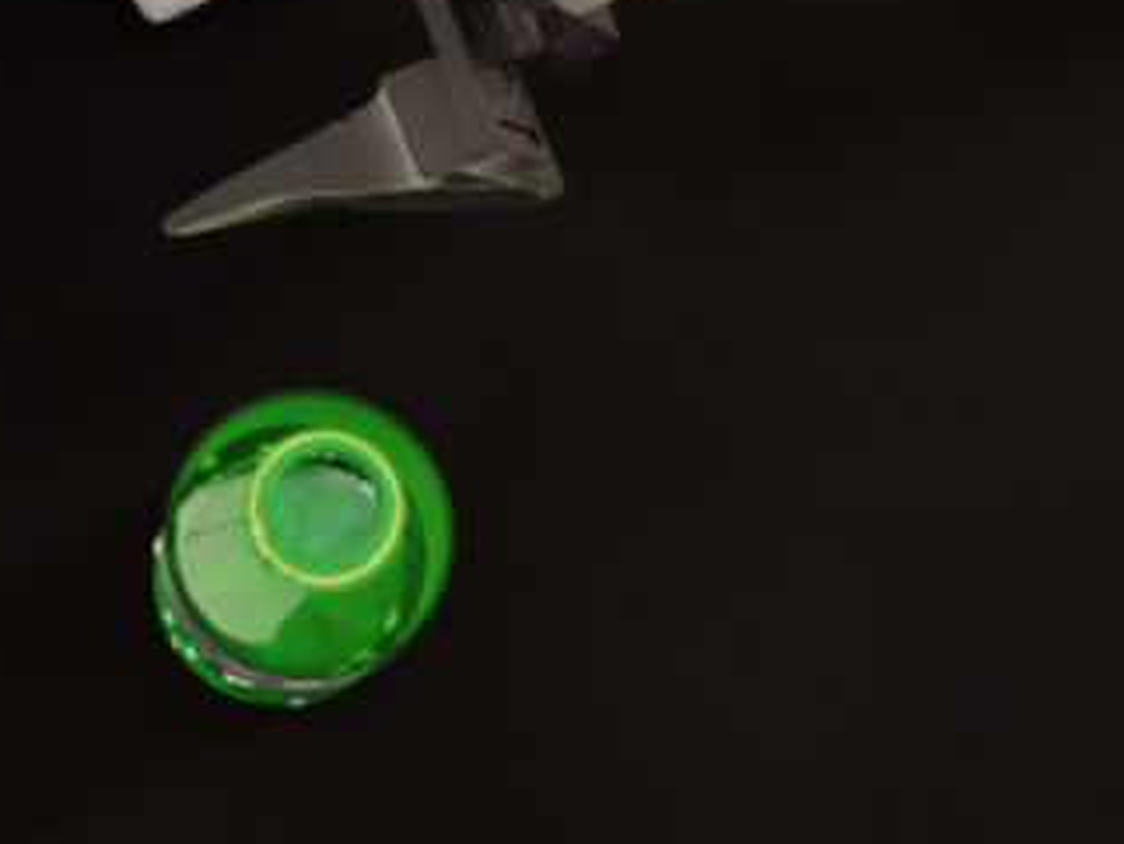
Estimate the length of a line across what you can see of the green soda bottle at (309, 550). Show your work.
Actual size ≈ 6.1 cm
Edge pixels: (165, 512), (444, 586)
Size in pixels = √((444 - 165)² + (586 - 512)²) = 289 px
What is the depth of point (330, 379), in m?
1.160
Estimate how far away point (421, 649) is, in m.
1.149
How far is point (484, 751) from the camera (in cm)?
114.5
